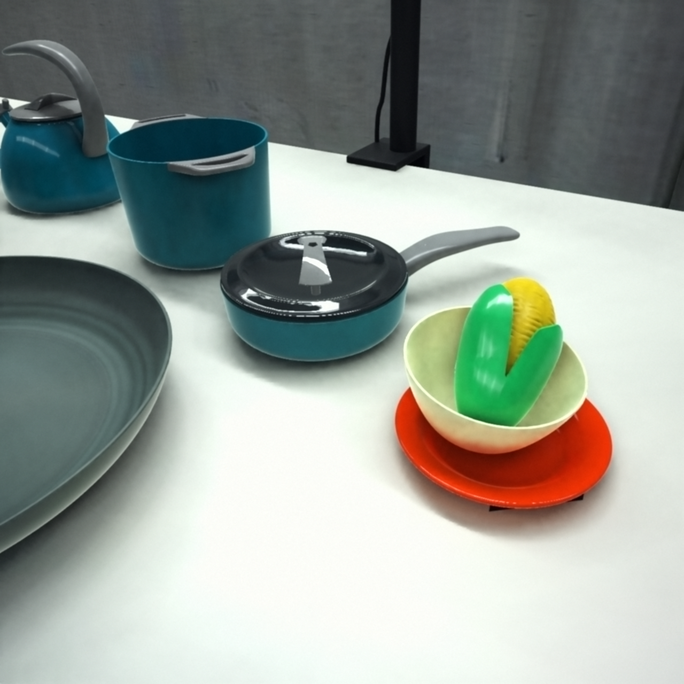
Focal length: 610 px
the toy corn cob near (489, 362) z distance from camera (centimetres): 25
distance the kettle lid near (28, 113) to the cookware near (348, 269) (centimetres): 34
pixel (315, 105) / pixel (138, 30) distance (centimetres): 48
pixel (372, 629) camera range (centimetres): 21
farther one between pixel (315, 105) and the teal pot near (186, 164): pixel (315, 105)
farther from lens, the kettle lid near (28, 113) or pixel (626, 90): pixel (626, 90)
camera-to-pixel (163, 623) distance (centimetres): 22
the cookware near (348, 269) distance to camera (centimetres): 37
